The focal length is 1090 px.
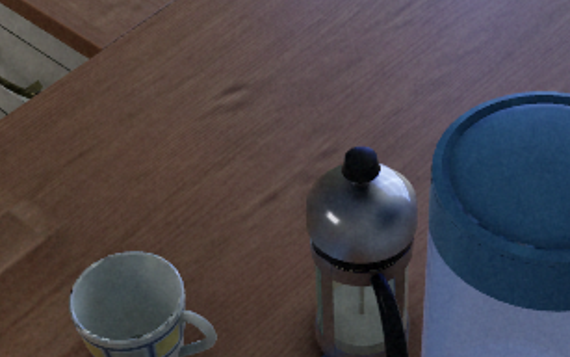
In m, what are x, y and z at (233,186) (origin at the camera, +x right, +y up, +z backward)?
(-0.044, -0.007, -0.911)

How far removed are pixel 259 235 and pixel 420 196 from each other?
13.6 centimetres

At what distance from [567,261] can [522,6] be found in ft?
1.846

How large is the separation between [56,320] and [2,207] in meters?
0.137

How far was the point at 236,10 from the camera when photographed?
3.536 ft

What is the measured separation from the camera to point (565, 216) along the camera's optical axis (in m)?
0.547

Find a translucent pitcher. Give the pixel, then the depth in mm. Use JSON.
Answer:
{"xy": [557, 220], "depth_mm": 546}

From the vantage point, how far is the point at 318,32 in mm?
1046

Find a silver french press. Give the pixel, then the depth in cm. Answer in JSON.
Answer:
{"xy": [372, 324], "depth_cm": 73.4}

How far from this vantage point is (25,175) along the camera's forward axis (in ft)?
3.067

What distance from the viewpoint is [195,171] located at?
92.6 centimetres

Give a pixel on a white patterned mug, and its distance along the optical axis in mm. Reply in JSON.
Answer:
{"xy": [145, 313], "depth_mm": 790}

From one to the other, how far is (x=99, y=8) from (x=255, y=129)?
0.812ft

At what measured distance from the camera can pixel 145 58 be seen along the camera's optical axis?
103.5cm

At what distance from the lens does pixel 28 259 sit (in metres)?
0.868

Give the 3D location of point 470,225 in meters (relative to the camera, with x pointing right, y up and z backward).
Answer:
(0.093, -0.024, -0.554)

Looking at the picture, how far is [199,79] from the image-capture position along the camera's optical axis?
100.9cm
